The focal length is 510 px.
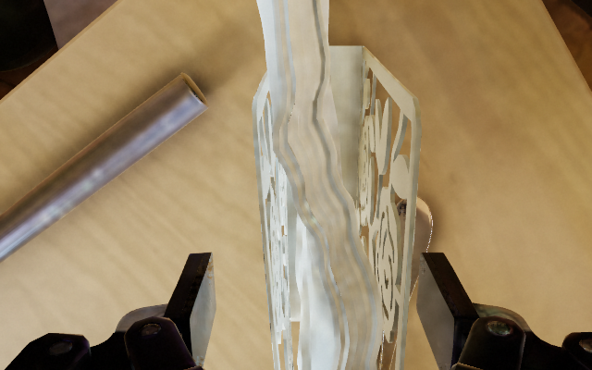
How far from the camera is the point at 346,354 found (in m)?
0.116

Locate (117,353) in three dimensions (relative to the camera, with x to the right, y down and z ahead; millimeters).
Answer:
(-41, 39, 118)

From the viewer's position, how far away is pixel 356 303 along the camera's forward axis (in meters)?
0.114

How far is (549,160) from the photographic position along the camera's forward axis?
272 millimetres

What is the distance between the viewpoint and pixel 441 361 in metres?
0.137

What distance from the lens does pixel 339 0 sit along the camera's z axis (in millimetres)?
247

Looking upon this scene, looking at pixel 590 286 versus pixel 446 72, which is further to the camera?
pixel 590 286

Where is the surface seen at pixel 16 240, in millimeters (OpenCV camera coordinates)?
(-138, 28, 255)

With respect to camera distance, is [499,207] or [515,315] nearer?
[515,315]

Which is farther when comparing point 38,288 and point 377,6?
point 38,288

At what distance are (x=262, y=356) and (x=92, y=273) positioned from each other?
0.111m

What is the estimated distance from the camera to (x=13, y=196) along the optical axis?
0.281 metres

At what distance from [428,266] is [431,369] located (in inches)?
7.62

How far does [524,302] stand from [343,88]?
0.165 meters

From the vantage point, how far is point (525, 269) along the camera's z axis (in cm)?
29.3

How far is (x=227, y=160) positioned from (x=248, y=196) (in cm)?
2.3

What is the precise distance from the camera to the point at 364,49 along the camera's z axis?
0.238 m
